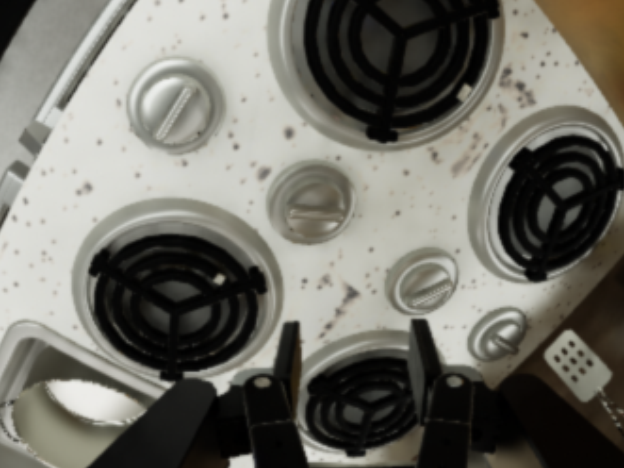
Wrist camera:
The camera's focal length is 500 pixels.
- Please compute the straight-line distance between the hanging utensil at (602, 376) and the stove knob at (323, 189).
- approximately 21.0 cm
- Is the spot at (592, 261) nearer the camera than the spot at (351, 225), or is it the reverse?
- the spot at (351, 225)
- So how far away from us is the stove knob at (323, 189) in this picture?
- approximately 26.9 cm
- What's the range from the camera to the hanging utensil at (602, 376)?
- approximately 26.6 cm
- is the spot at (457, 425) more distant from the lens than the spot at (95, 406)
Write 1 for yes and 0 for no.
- 0
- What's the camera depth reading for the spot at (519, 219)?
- approximately 29.6 cm
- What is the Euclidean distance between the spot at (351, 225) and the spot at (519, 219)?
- approximately 10.8 cm
